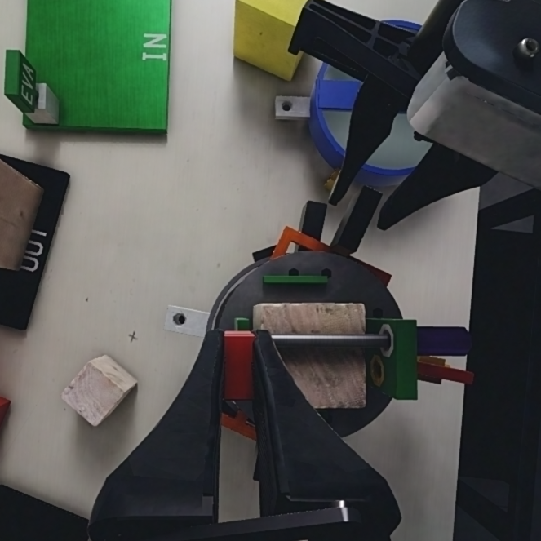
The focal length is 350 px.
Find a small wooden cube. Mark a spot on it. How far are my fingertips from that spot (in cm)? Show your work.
Where the fingertips would meet: at (238, 349), depth ≈ 13.8 cm
Small wooden cube: at (99, 373), depth ≈ 29.0 cm
Forward = object depth - fingertip depth = 29.0 - 13.8 = 15.2 cm
Right of the fingertips ≈ -10.9 cm
Down from the fingertips ≈ 3.8 cm
Total distance = sqrt(forward^2 + right^2 + down^2) = sqrt(15.2^2 + (-10.9)^2 + 3.8^2) = 19.1 cm
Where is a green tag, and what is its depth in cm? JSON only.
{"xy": [18, 88], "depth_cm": 27.2}
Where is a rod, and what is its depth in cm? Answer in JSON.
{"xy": [380, 339], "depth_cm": 15.7}
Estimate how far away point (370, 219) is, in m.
0.236
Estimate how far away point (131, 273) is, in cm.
33.2
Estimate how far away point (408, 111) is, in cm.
12.1
